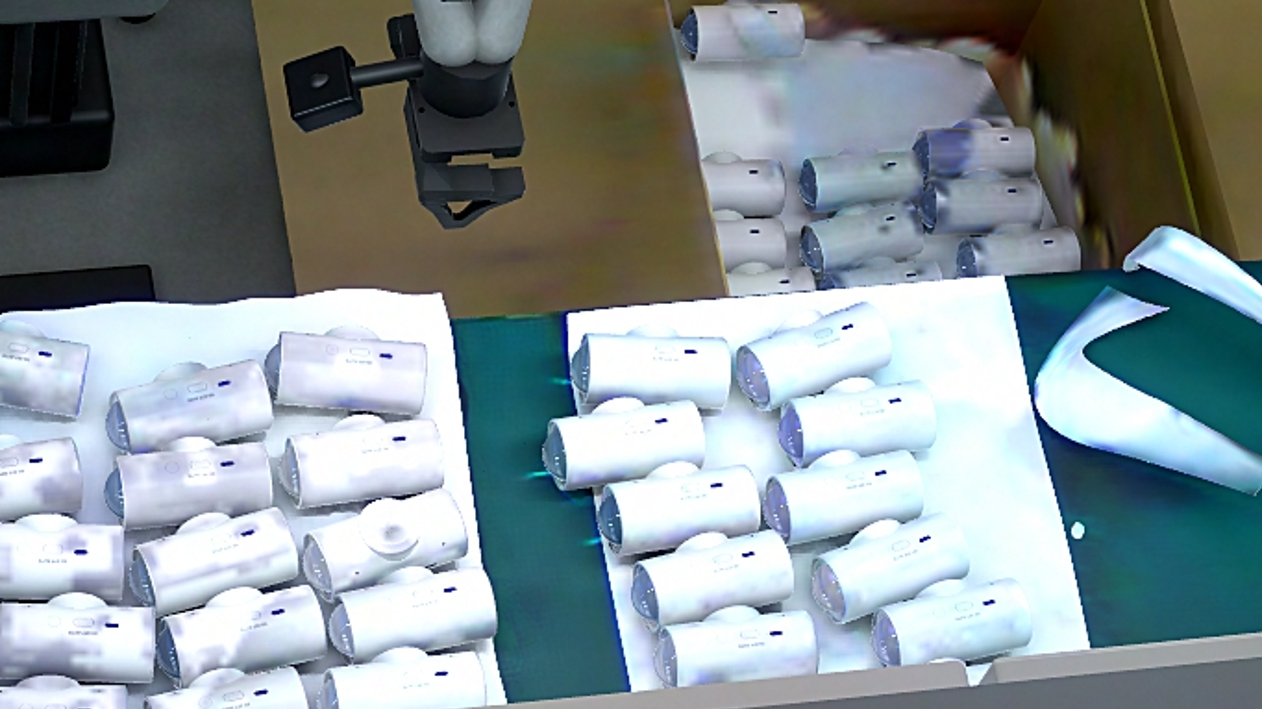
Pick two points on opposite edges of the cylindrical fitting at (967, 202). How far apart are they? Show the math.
Real span ≈ 10.8 cm
Opposite edges: (917, 202), (1043, 202)
Apparent span = 1043 - 917 = 126 px
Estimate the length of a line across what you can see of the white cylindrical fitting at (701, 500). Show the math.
Real span ≈ 10.7 cm
Opposite edges: (598, 517), (758, 491)
Apparent span = √((758 - 598)² + (517 - 491)²) = 162 px
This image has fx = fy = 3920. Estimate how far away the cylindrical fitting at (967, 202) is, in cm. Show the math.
Depth = focal length · real span / apparent span = 3920 · 10.8 / 126 = 336.0 cm
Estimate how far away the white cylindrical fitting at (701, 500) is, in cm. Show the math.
Depth = focal length · real span / apparent span = 3920 · 10.7 / 162 = 258.9 cm
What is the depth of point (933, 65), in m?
3.45
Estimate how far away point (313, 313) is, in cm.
262.5
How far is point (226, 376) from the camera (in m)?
2.54
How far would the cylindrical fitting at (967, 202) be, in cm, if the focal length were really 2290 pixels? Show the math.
Depth = focal length · real span / apparent span = 2290 · 10.8 / 126 = 196.3 cm
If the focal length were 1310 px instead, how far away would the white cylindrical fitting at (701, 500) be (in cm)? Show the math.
Depth = focal length · real span / apparent span = 1310 · 10.7 / 162 = 86.5 cm
